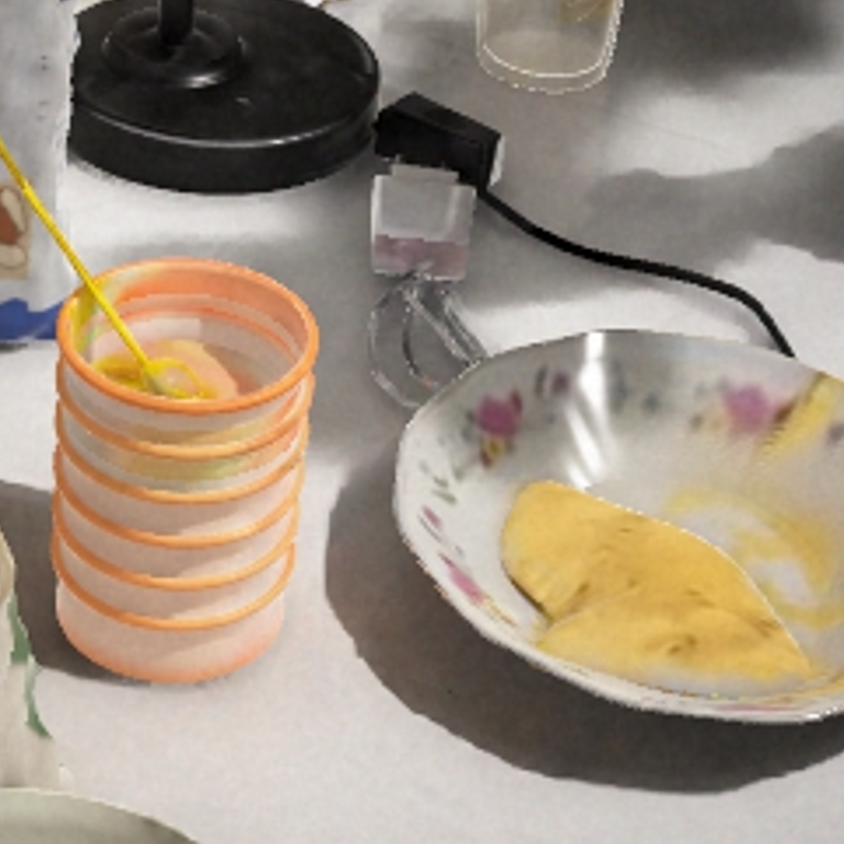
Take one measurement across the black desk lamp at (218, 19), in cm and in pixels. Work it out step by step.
Actual size ≈ 13.0 cm
Edge pixels: (84, 8), (356, 32)
Size in pixels = sqrt((356 - 84)^2 + (32 - 8)^2) = 273 px
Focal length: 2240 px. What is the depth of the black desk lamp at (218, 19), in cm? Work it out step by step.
Distance from the camera = focal length * actual size / size in pixels = 2240 * 13.0 / 273 = 106.7 cm
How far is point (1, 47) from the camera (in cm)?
79.3
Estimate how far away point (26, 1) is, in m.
0.788
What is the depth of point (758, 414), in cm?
84.9
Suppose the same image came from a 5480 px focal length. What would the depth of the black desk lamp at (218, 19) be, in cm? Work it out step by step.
Distance from the camera = focal length * actual size / size in pixels = 5480 * 13.0 / 273 = 261.0 cm
